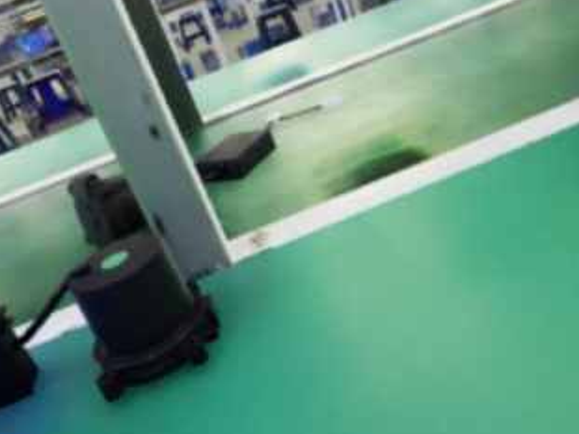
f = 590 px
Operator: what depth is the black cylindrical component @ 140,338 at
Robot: Roughly 31.2 cm
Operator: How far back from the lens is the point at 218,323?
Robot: Roughly 34.1 cm
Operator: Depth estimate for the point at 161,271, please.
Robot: Roughly 31.4 cm
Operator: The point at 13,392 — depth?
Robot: Roughly 34.8 cm
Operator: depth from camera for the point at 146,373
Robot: Roughly 31.5 cm
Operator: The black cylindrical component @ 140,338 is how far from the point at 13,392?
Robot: Roughly 9.8 cm
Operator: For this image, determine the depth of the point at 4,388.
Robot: Roughly 34.6 cm
